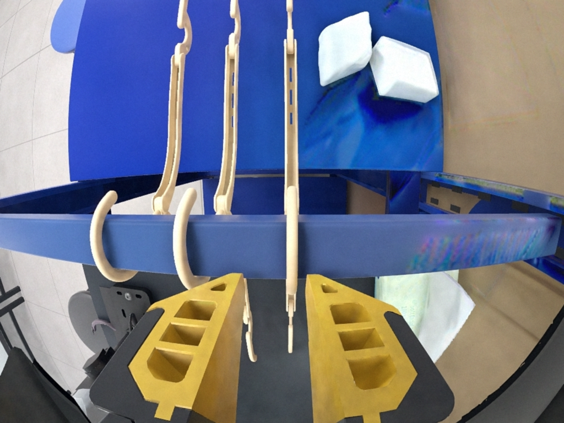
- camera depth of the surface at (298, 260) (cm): 10.4
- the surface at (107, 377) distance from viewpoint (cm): 4.2
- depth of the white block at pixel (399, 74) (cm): 22.1
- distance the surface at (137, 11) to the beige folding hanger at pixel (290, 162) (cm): 31.1
